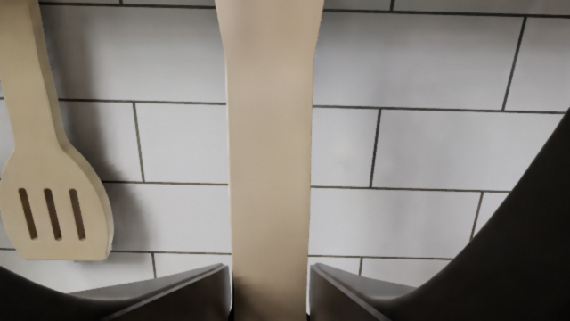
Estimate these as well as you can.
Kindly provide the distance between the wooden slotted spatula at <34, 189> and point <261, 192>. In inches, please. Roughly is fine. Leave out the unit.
5
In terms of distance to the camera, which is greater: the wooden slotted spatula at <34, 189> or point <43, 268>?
point <43, 268>
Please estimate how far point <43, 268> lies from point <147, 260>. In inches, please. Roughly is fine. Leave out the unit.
2
